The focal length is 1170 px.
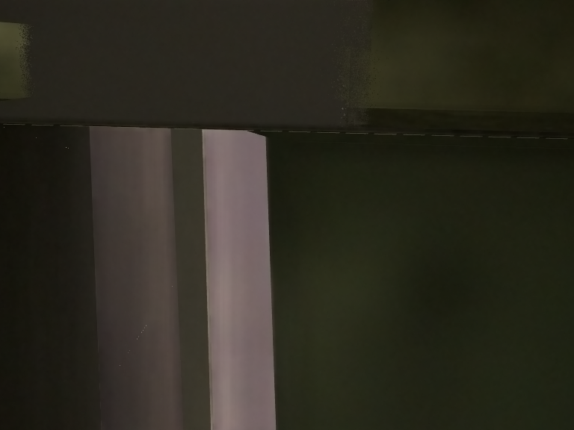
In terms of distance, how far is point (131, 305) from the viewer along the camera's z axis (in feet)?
3.220

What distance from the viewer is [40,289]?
0.693 metres

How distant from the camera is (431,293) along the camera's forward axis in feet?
1.483

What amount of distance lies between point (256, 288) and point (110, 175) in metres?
0.153

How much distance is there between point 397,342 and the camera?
46.4 cm

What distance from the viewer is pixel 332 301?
0.457 m

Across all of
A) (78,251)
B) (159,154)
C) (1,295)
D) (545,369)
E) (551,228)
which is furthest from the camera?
(159,154)

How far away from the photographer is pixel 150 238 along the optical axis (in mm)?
951

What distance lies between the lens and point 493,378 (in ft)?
1.542

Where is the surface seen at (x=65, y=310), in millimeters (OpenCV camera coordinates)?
(-145, 63, 765)

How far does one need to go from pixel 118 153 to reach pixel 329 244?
49.9cm

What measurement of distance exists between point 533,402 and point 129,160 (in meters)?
0.513

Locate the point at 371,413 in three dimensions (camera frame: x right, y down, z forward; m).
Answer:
(0.035, 0.082, 0.482)

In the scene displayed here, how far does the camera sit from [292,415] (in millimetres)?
495

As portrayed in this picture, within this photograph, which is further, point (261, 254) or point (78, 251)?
point (261, 254)

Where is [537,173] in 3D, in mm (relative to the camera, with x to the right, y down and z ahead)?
(91, -15, 425)

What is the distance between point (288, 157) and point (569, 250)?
0.111 meters

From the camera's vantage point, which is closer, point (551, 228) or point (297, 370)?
point (551, 228)

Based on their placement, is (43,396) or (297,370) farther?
(43,396)

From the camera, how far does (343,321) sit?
460 millimetres

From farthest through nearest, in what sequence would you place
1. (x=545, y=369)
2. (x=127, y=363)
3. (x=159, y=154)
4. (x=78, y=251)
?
1. (x=127, y=363)
2. (x=159, y=154)
3. (x=78, y=251)
4. (x=545, y=369)

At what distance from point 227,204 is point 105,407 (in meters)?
0.234
